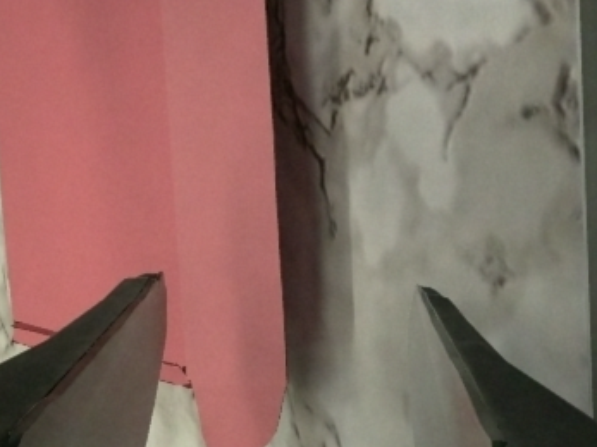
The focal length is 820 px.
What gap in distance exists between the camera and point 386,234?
7.19 inches

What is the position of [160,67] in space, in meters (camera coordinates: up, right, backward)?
(0.034, -0.030, -0.180)

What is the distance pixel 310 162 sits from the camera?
194 millimetres

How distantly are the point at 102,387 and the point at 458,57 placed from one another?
3.80 inches

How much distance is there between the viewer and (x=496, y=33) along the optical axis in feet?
0.521

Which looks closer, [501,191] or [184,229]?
[501,191]

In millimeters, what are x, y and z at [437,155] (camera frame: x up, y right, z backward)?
(14, 29, -171)

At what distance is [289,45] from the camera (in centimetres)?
19.3

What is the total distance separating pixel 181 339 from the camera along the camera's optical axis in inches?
7.41

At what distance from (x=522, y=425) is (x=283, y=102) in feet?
0.406

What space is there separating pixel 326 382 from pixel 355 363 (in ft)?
0.036

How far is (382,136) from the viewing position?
0.179 meters

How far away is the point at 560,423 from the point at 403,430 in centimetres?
10.3

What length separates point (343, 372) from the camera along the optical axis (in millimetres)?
196

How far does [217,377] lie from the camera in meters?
0.186

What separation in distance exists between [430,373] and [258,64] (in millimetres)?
79

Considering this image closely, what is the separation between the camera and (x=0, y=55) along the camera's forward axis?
22.8 centimetres

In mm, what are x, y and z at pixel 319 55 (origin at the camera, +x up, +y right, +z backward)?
(38, 5, -188)
